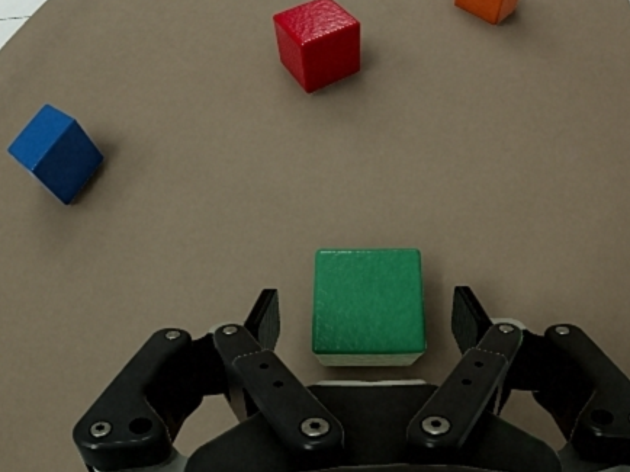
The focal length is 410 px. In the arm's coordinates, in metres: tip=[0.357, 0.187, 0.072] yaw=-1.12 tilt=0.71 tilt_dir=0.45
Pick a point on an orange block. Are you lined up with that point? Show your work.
Orange block: pixel (492, 2)
Where the gripper would land if it went straight down: (364, 322)
Offset right in the image ≈ 0.123 m
Offset up in the image ≈ 0.273 m
Image right, in the arm's axes = (cos(yaw), sin(yaw)) = (cos(-1.12), sin(-1.12)) = (0.436, -0.900)
Image up, in the arm's axes = (-sin(yaw), cos(yaw)) = (0.900, 0.436)
Move = offset right · image right + offset up · image up = 0.123 · (0.436, -0.900) + 0.273 · (0.900, 0.436) = (0.299, 0.008) m
Target = tip + move = (0.357, 0.187) + (0.299, 0.008) = (0.656, 0.195) m
Length of the move = √(0.299² + 0.008²) = 0.299 m
Lined up (within 0.02 m)? 0.299 ≥ 0.02, so no
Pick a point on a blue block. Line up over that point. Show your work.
Blue block: pixel (63, 167)
Where the gripper would land if it went straight down: (364, 322)
Offset right in the image ≈ -0.212 m
Offset up in the image ≈ 0.088 m
Image right, in the arm's axes = (cos(yaw), sin(yaw)) = (cos(-1.12), sin(-1.12)) = (0.436, -0.900)
Image up, in the arm's axes = (-sin(yaw), cos(yaw)) = (0.900, 0.436)
Move = offset right · image right + offset up · image up = -0.212 · (0.436, -0.900) + 0.088 · (0.900, 0.436) = (-0.013, 0.229) m
Target = tip + move = (0.357, 0.187) + (-0.013, 0.229) = (0.344, 0.416) m
Length of the move = √((-0.013)² + 0.229²) = 0.229 m
Lined up already (within 0.02 m)? 0.229 ≥ 0.02, so no
